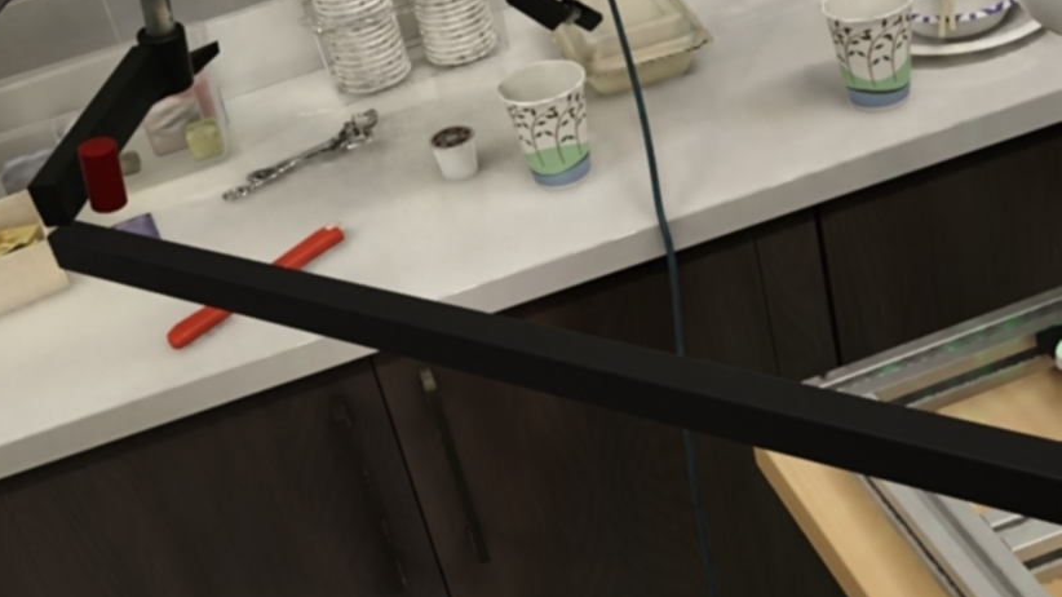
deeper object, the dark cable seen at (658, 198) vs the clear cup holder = The clear cup holder
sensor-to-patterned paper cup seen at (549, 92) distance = 166 cm
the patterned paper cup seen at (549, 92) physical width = 7 cm
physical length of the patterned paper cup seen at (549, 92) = 13 cm
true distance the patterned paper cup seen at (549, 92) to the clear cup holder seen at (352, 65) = 34 cm
